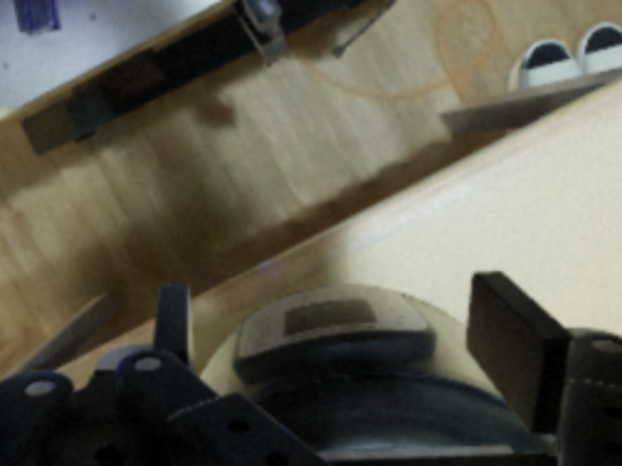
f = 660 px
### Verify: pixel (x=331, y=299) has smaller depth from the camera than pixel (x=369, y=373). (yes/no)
no

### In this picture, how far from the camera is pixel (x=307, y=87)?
131.7 cm

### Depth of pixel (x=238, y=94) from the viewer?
131.2 cm

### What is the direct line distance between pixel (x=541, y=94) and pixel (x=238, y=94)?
60.6 cm

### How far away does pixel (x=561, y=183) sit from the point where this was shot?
58.6 cm

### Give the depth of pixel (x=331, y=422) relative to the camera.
33.9 cm

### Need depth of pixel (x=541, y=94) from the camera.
90.1 cm

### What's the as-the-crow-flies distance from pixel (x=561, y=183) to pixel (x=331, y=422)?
34.2 cm

